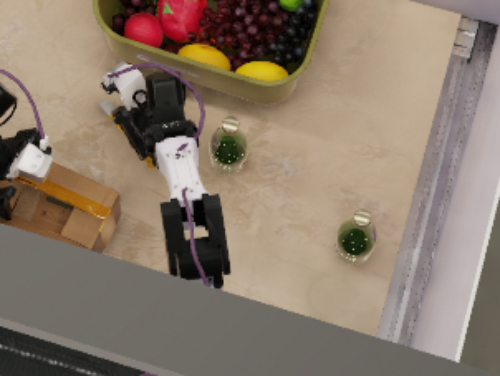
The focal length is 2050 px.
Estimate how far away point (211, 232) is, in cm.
309.0
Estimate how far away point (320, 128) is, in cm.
355.6
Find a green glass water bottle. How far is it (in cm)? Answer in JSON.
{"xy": [351, 247], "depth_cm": 338.0}
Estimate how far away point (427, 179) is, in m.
3.538
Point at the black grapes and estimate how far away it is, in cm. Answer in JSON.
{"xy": [287, 40], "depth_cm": 356.5}
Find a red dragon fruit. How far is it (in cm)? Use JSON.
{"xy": [176, 9], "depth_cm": 353.4}
